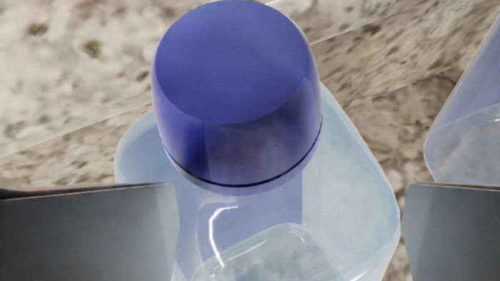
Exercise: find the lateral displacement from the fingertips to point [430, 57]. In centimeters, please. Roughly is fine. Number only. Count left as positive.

-7

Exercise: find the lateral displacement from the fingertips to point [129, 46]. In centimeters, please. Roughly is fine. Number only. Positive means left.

5

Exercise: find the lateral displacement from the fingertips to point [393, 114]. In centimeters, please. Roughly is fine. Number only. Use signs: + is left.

-6

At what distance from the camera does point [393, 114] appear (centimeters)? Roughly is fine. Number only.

30

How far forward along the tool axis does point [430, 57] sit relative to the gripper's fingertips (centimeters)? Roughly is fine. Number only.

17

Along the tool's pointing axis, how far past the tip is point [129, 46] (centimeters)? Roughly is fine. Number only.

7

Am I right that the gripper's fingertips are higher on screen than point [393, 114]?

no

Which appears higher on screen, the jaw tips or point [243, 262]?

the jaw tips

